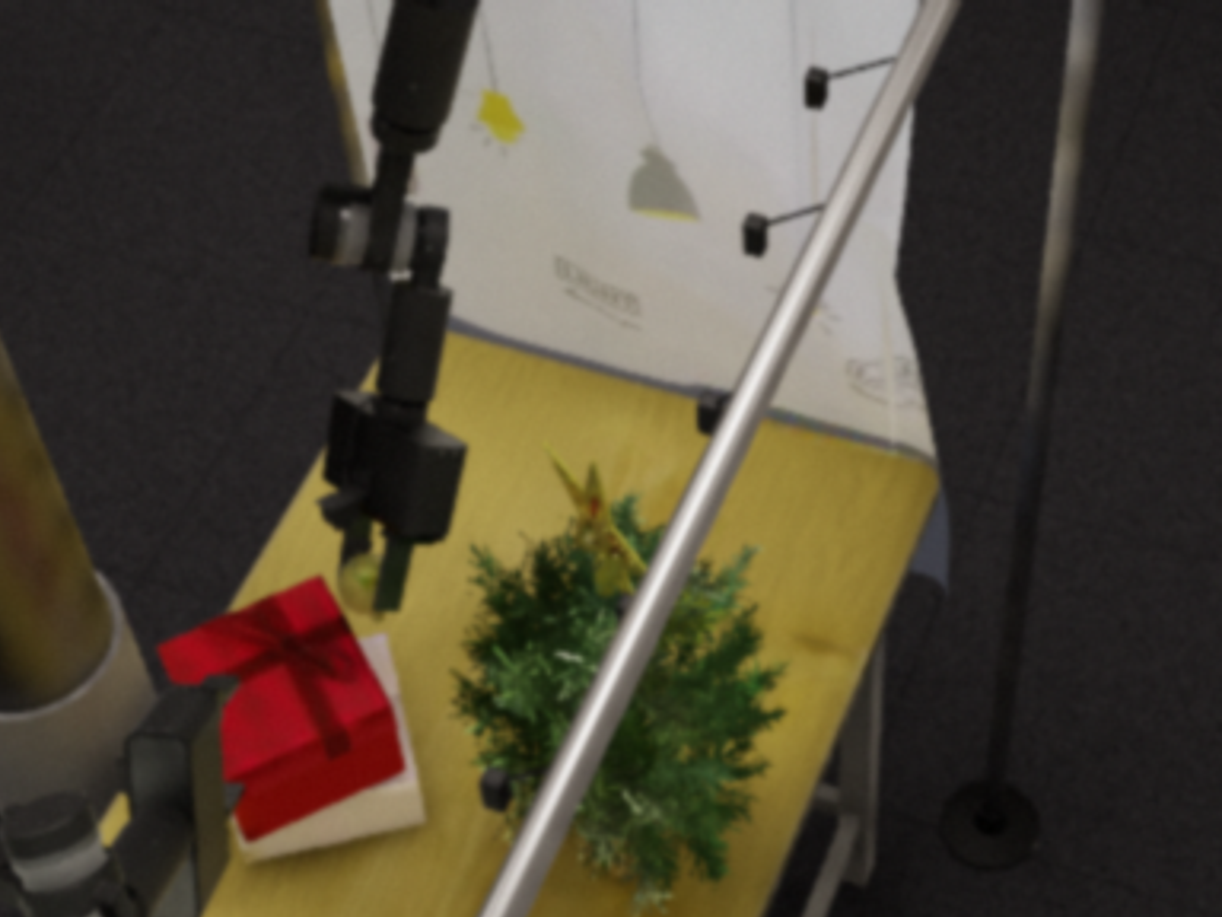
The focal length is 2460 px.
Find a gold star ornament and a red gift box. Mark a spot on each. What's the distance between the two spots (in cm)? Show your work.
Gold star ornament: pixel (596, 517), depth ≈ 175.0 cm
Red gift box: pixel (268, 819), depth ≈ 204.7 cm
Offset across the image ≈ 37.1 cm
Depth offset = 204.7 - 175.0 = 29.7 cm
Distance = √(offset across the image² + depth offset²) = √(37.1² + 29.7²) = 47.5 cm
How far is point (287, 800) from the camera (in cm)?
204.0
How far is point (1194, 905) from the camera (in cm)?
288.4
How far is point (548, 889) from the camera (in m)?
2.107
